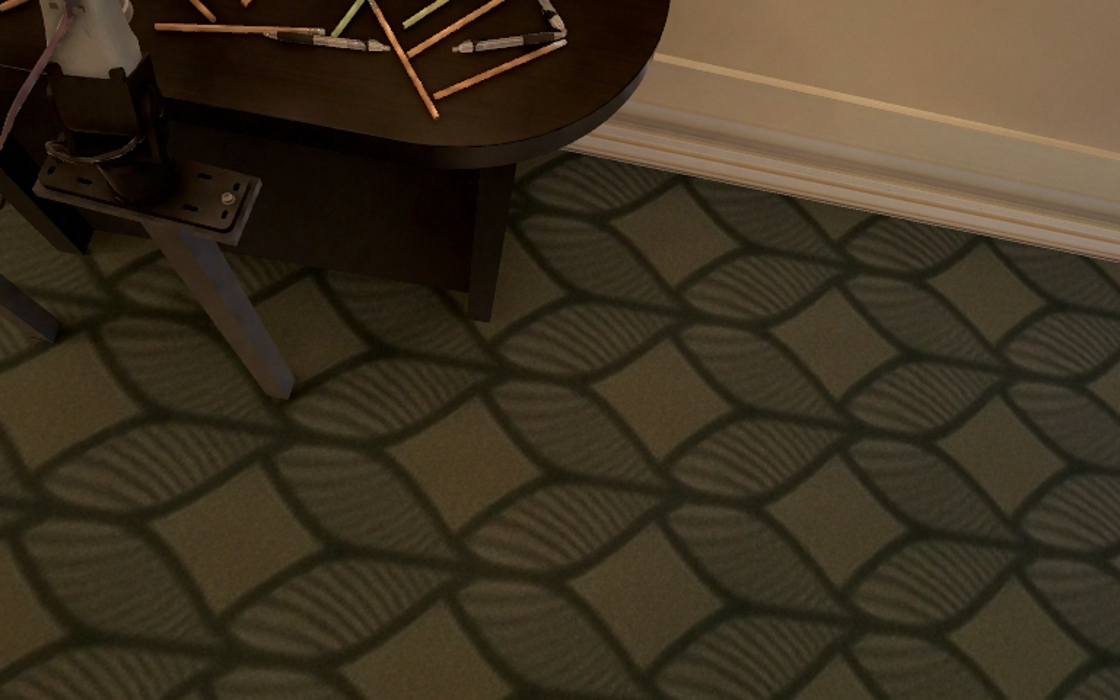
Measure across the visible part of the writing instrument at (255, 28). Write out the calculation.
True size ≈ 18.8 cm
Endpoints: (154, 26), (325, 31)
Apparent size = sqrt((325 - 154)^2 + (31 - 26)^2) = 171 px
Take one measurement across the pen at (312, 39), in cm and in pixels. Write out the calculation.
True size ≈ 13.8 cm
Endpoints: (265, 35), (386, 46)
Apparent size = sqrt((386 - 265)^2 + (46 - 35)^2) = 121 px
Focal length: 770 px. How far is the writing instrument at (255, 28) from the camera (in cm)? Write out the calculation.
Distance = focal length * true size / apparent size = 770 * 18.8 / 171 = 84.7 cm
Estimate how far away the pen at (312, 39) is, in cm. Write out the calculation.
Distance = focal length * true size / apparent size = 770 * 13.8 / 121 = 87.8 cm
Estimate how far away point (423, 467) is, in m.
1.50
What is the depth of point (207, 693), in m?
1.31
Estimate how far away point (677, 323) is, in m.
1.69
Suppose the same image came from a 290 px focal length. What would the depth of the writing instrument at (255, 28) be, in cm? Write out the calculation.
Distance = focal length * true size / apparent size = 290 * 18.8 / 171 = 31.9 cm
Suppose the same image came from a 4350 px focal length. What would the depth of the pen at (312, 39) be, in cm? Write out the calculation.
Distance = focal length * true size / apparent size = 4350 * 13.8 / 121 = 496.1 cm
